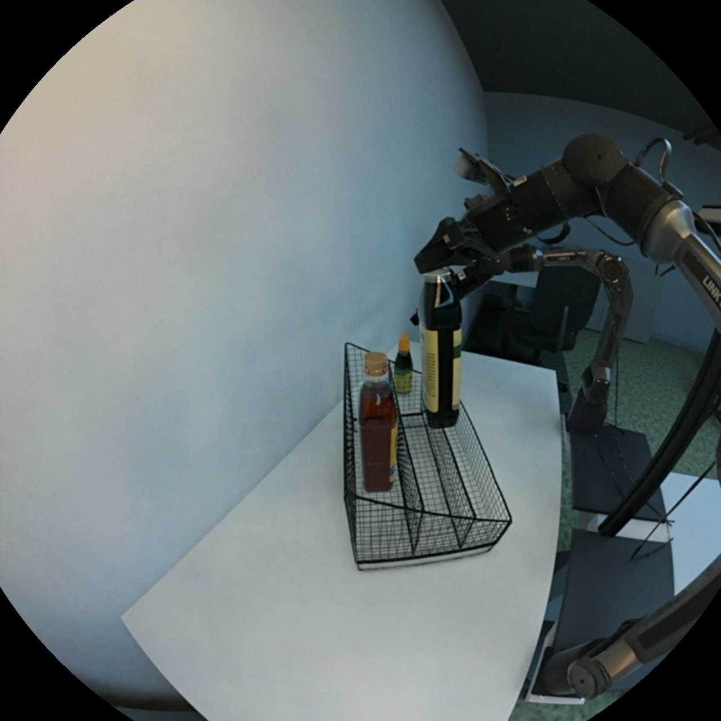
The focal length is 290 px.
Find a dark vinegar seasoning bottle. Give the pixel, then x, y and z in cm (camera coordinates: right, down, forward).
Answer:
[437, 290], at (9.0, -8.1, 32.7)

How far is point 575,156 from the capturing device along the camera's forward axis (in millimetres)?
157

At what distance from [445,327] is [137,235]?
399 mm

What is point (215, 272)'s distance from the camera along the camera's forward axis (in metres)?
0.39

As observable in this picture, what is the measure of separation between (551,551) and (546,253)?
1.874 ft

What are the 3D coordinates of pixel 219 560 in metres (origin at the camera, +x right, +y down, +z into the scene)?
(-0.249, 0.355, 0.394)

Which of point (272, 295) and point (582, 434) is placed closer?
point (272, 295)

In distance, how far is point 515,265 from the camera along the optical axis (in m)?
0.52

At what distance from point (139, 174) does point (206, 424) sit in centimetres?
38.3

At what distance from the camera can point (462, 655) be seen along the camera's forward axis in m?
0.25

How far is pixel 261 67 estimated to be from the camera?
0.31m

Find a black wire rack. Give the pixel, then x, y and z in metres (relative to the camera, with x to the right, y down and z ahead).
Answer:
(348, 495), at (-0.012, 0.136, 0.273)

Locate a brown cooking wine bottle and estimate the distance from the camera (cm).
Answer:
(377,421), 40.0 cm

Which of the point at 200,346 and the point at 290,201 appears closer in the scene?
the point at 200,346

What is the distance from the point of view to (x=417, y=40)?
0.74 m

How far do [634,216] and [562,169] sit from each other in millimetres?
77

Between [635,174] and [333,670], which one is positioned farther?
[333,670]

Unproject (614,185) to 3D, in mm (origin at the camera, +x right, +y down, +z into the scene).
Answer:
(195, -135, 136)

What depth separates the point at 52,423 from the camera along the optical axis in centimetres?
20.0

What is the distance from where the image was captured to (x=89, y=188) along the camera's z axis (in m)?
0.19
